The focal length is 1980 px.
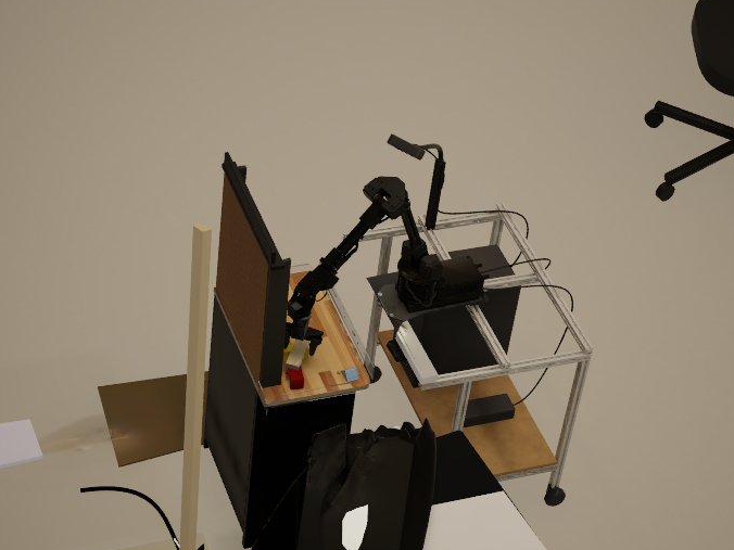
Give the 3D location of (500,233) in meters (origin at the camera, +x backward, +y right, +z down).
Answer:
(-4.987, 0.335, -0.104)

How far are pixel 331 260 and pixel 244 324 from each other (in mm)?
271

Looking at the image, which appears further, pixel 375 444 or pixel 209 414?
pixel 209 414

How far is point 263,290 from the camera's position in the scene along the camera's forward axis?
4.230 m

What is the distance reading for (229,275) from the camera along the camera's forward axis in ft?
14.688

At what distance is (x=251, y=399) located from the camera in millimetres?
4459

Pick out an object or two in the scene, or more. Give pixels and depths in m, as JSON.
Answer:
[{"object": "black jacket", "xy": [390, 486], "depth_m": 4.195}]

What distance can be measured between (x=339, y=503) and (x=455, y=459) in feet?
1.090

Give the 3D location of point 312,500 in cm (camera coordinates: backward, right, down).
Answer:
(-414.8, -11.5, 47.3)

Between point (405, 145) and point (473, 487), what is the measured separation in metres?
0.786

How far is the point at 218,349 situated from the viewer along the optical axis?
4.671 meters

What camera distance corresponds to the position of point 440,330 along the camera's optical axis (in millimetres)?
4845

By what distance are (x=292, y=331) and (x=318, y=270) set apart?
0.154 m

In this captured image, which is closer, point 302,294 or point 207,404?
point 302,294

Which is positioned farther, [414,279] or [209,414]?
[209,414]

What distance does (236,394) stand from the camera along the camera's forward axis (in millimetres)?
4580

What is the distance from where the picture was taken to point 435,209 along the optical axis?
479.5cm

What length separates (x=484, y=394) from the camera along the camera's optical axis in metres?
4.970
